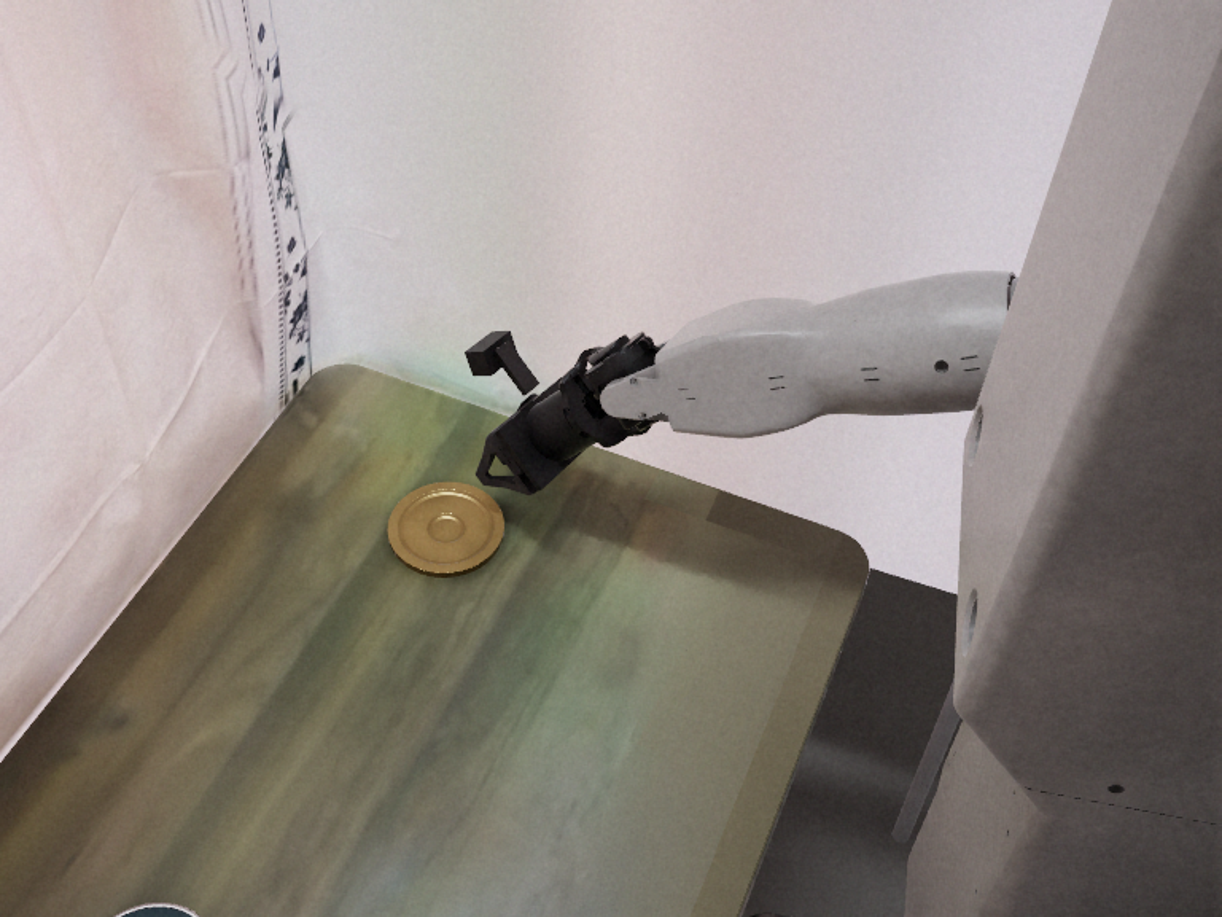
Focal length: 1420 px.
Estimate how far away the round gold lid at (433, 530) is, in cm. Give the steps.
True span ≈ 11.0 cm
Edges: (388, 530), (504, 530)
Span in pixels = 504 - 388 = 116 px
Distance = focal length × true span / span in pixels = 1420 × 11.0 / 116 = 134.7 cm
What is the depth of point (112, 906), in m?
1.108
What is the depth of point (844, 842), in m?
1.967
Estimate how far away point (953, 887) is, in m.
0.907
